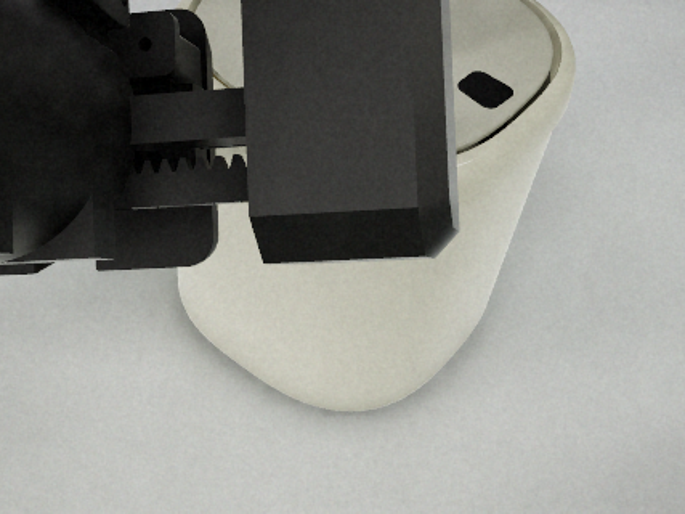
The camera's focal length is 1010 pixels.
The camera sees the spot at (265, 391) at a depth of 406 mm.
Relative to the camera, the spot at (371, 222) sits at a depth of 196 mm.
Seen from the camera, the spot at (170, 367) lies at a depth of 408 mm.
